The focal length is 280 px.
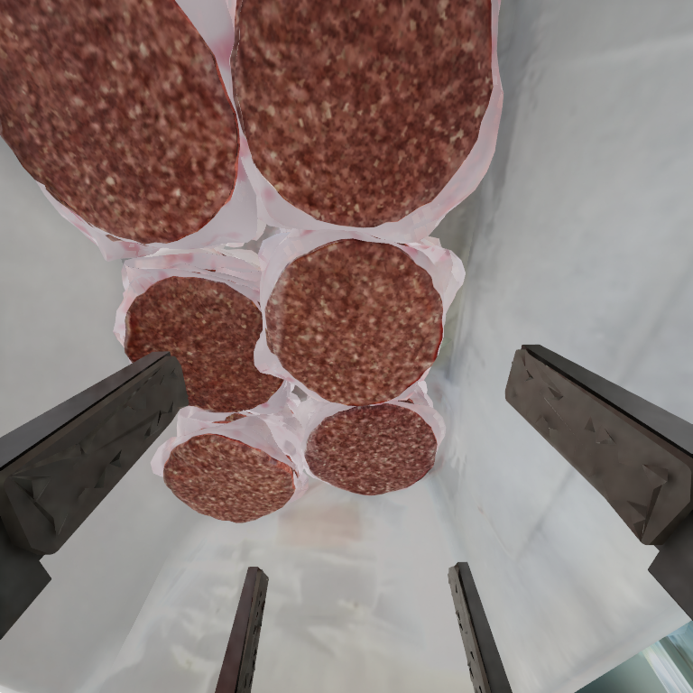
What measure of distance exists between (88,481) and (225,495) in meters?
0.251

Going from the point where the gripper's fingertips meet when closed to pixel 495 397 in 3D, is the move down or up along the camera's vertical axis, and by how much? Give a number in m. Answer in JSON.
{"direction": "down", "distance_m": 0.027}

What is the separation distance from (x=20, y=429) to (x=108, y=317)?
210 millimetres

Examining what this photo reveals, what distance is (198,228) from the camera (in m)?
0.161

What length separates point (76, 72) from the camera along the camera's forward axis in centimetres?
12.6

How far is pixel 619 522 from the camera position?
0.110m

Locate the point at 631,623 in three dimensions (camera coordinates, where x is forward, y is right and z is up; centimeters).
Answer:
(10.9, 11.2, -10.9)

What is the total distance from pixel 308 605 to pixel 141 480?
0.584ft

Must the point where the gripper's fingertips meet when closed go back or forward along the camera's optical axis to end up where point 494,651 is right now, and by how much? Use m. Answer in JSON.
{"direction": "forward", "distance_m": 0.030}

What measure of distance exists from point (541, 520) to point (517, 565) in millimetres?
51

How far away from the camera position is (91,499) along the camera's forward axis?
46 millimetres

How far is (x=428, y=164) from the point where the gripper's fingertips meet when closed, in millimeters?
124

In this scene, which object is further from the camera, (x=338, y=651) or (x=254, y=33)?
(x=338, y=651)

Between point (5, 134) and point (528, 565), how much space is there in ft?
1.206

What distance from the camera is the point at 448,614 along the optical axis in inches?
9.02

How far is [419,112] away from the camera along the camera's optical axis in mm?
127

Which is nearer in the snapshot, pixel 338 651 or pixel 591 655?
pixel 591 655

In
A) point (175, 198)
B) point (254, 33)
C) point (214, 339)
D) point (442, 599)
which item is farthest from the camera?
point (442, 599)

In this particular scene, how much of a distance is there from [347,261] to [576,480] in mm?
157

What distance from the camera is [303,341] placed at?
188 mm

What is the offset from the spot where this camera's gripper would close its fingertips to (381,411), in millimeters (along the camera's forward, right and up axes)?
(164, 30, -47)

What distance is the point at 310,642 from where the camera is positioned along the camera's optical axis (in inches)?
8.54

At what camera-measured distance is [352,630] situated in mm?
222

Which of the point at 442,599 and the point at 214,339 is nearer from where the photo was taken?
the point at 214,339

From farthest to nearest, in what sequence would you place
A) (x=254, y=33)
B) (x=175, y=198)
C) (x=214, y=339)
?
(x=214, y=339), (x=175, y=198), (x=254, y=33)

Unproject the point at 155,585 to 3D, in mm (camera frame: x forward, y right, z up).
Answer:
(248, -171, -214)

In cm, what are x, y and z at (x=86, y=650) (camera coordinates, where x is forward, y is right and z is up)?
(19.7, -18.5, -21.5)
